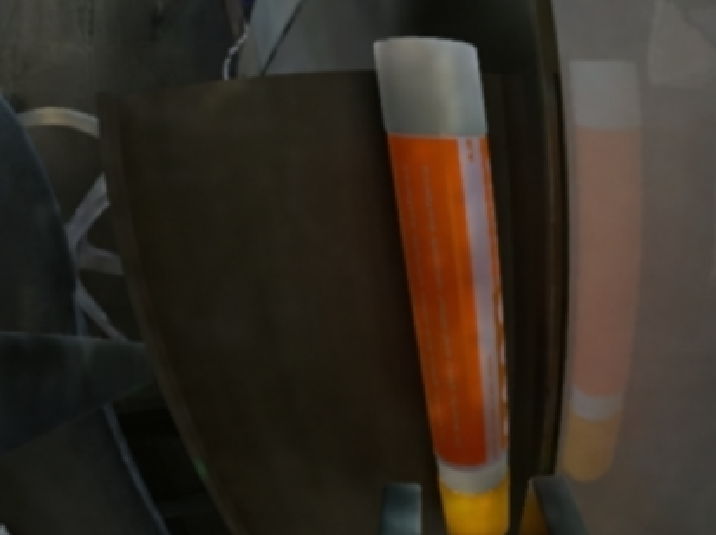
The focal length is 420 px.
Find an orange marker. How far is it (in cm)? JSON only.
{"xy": [437, 142], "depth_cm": 6.4}
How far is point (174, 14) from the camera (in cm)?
71.5
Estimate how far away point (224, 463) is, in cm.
7.0
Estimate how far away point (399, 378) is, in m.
0.087
